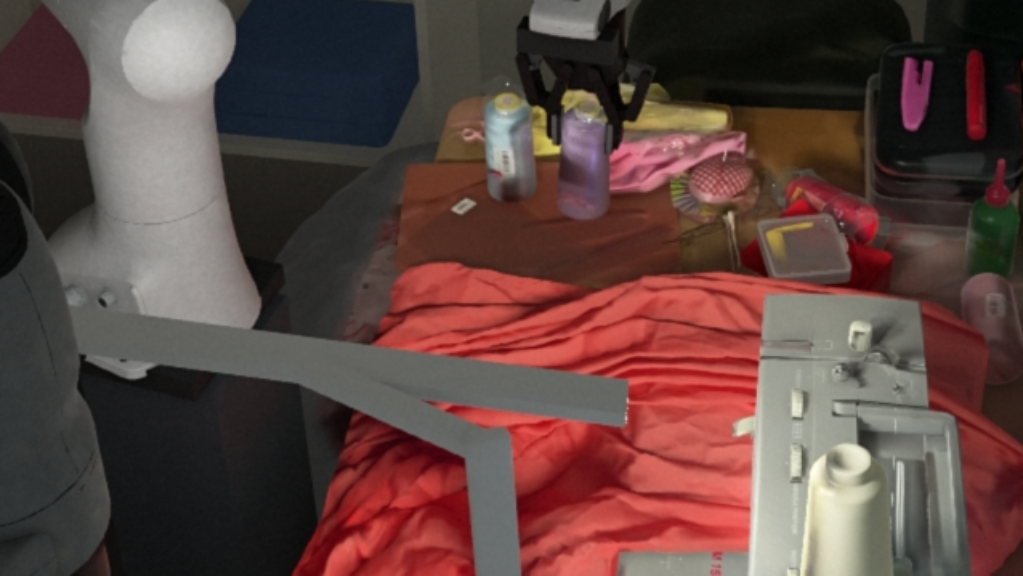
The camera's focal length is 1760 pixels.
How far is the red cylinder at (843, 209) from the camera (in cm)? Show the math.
Actual span ≈ 13.0 cm
Edge pixels: (776, 180), (889, 229)
Span in the image = √((889 − 776)² + (229 − 180)²) = 123 px
Depth = focal length × actual span ÷ span in the image = 1760 × 13.0 ÷ 123 = 186.0 cm
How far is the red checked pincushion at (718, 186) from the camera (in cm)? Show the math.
Actual span ≈ 7.4 cm
Edge pixels: (689, 186), (760, 186)
Span in the image = 760 − 689 = 71 px
Depth = focal length × actual span ÷ span in the image = 1760 × 7.4 ÷ 71 = 183.4 cm
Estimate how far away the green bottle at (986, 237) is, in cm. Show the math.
Actual span ≈ 4.7 cm
Edge pixels: (967, 235), (1016, 241)
Span in the image = √((1016 − 967)² + (241 − 235)²) = 49 px
Depth = focal length × actual span ÷ span in the image = 1760 × 4.7 ÷ 49 = 168.8 cm
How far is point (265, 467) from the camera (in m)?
1.651
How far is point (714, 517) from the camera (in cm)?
137.8
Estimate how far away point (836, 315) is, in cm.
127.8
